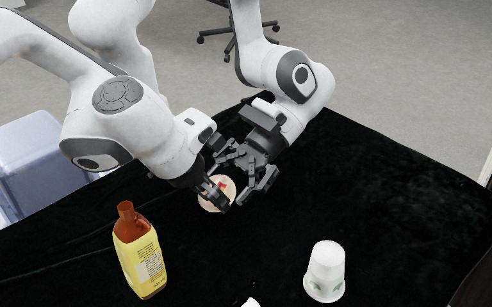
[request] What's the grasp width for the yellow bottle at (140, 270)?
[reply] Around 70 mm, I'd say.
[request] Camera distance of the yellow bottle at (140, 270)?
[reply] The camera is 703 mm from the yellow bottle at (140, 270).
